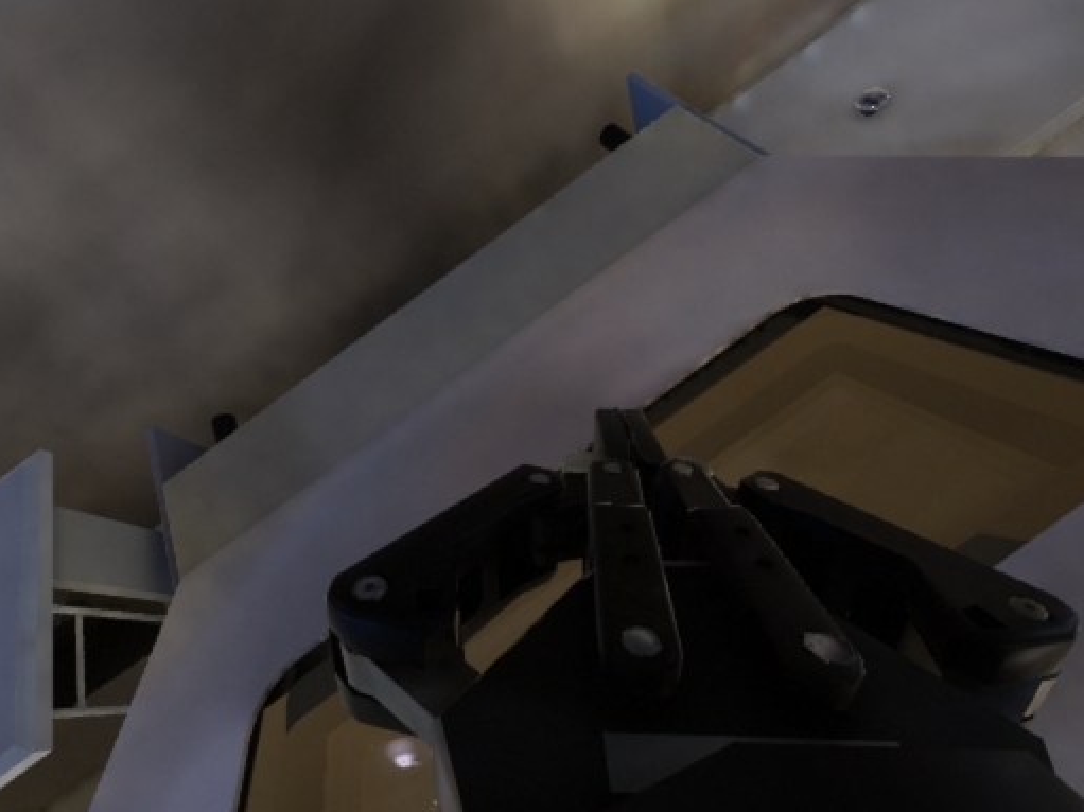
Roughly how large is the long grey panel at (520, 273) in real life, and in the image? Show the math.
Physical size ~ 71.7 cm
Edge pixels: (169, 530), (718, 130)
Size in pixels = sqrt((718 - 169)**2 + (530 - 130)**2) = 679 px
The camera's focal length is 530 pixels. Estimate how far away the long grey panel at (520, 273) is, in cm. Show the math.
Depth = focal length * physical size / size in pixels = 530 * 71.7 / 679 = 56.0 cm
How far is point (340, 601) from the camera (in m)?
0.09
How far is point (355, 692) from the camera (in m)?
0.09
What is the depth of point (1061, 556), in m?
0.17
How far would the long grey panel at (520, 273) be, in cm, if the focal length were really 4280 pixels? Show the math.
Depth = focal length * physical size / size in pixels = 4280 * 71.7 / 679 = 452.0 cm
